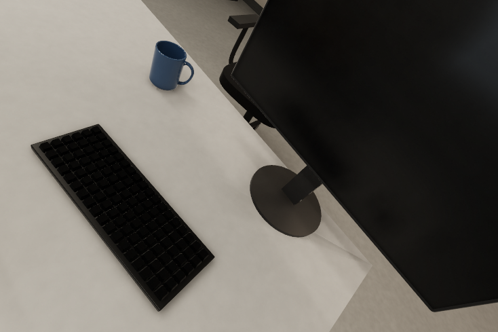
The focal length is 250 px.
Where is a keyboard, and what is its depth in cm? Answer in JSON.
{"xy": [167, 240], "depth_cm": 43.2}
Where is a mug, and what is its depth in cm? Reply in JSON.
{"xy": [163, 75], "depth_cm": 64.4}
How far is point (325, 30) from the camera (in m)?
0.413
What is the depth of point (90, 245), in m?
0.400
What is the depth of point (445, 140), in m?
0.340
